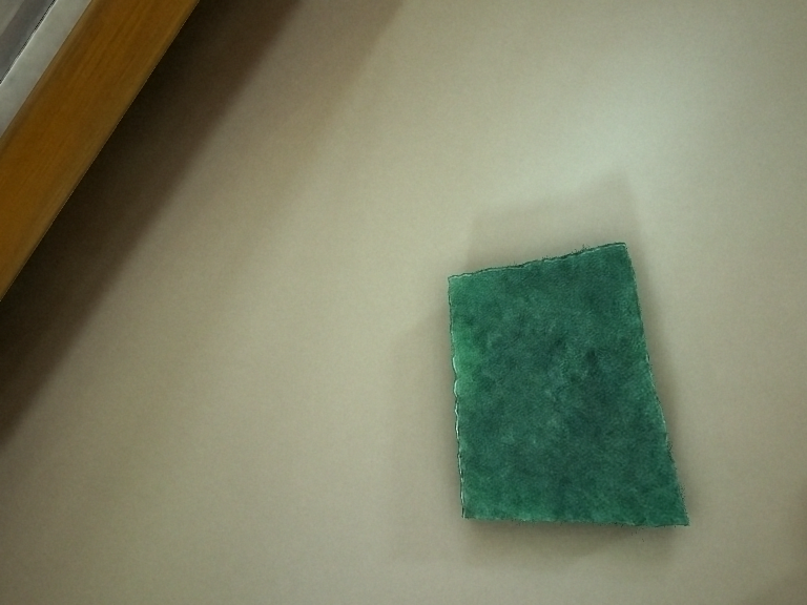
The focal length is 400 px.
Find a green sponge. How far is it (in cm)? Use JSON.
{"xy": [564, 357], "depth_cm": 12.3}
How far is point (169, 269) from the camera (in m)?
0.248
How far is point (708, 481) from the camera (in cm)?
11.8
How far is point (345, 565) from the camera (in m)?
0.154
